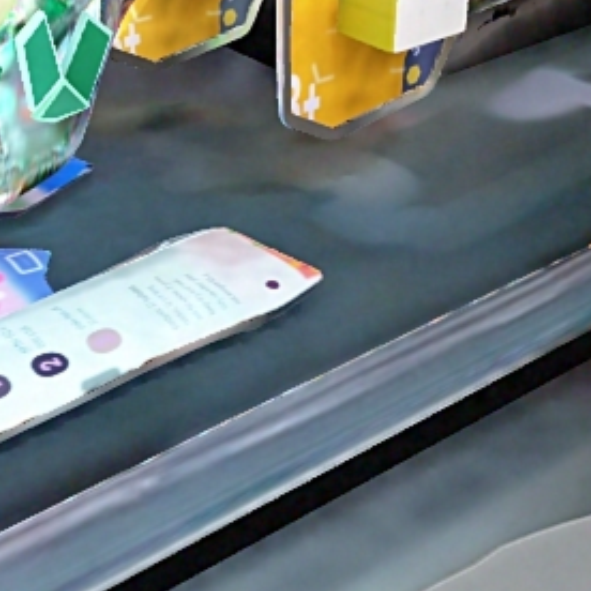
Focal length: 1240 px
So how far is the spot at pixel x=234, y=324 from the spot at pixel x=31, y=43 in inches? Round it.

7 in

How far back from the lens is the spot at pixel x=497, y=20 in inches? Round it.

35 in

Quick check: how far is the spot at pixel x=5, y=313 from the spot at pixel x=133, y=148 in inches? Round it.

8 in

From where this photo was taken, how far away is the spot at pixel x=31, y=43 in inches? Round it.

23 in

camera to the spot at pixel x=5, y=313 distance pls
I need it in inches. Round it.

24 in

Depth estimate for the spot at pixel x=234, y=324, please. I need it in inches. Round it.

23 in

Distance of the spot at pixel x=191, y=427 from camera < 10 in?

no

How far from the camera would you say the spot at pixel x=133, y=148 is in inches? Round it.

31 in

